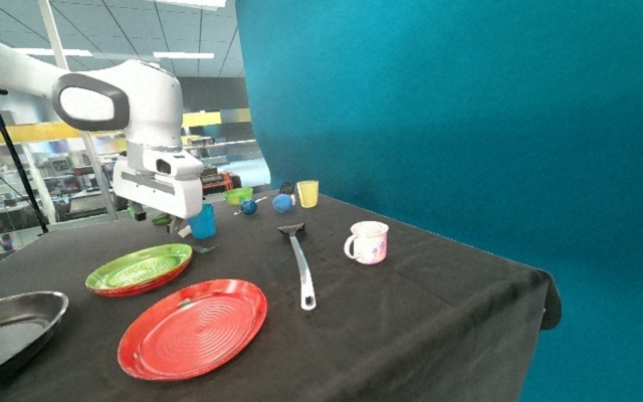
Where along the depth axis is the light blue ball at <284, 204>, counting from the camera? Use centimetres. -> Estimated at 87.1 cm.
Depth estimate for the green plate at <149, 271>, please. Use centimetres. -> Its depth is about 53.7 cm.
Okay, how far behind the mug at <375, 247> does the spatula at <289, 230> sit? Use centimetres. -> I'd say 11.6 cm.
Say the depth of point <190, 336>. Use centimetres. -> Depth: 36.0 cm.
